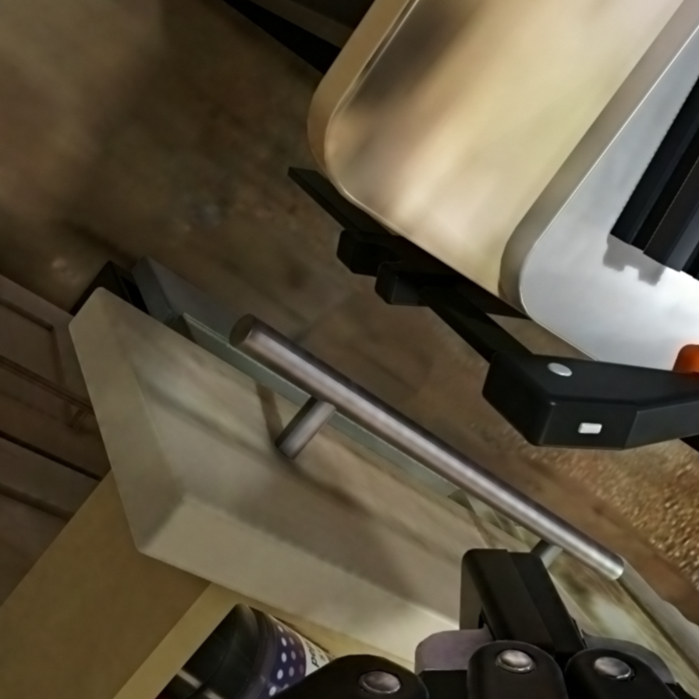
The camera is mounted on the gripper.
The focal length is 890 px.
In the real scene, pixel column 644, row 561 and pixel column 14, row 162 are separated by 1.32 m, point to point.
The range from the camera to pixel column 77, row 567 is 0.28 m.
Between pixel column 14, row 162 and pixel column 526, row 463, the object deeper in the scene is pixel column 526, row 463.
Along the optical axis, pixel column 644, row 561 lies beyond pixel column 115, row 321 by 1.43 m.
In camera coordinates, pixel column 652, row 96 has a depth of 0.26 m.
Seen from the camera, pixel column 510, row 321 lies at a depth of 1.30 m.
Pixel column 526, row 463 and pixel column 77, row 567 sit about 1.23 m from each other.
